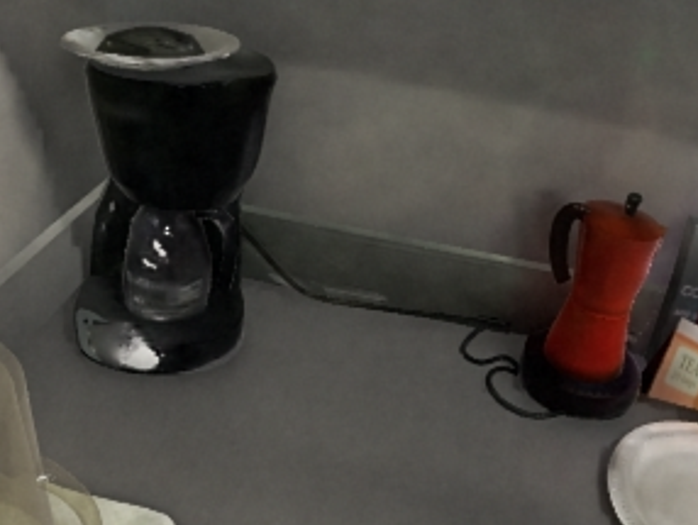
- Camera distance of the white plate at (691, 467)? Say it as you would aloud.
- seven hundred fifteen millimetres
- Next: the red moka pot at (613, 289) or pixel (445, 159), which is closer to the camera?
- the red moka pot at (613, 289)
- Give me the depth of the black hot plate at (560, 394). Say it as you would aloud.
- seven hundred sixty-four millimetres
